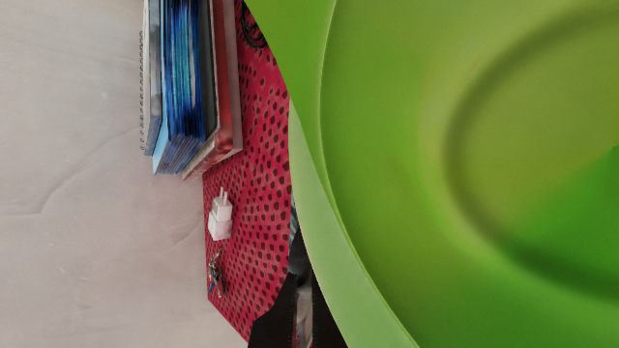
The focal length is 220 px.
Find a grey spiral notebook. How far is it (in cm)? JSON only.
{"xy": [154, 127], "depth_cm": 25.6}
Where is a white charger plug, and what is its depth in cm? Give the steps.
Pixel: (224, 225)
Endpoints: (220, 186), (220, 239)
Size in the image = 239 - 186 = 53 px
True size ≈ 7.1 cm
Depth = focal length × true size / size in the image = 220 × 7.1 / 53 = 29.5 cm
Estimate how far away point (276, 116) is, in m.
0.21
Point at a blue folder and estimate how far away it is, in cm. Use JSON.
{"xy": [165, 100], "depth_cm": 22.6}
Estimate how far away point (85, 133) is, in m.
0.39
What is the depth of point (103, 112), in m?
0.41
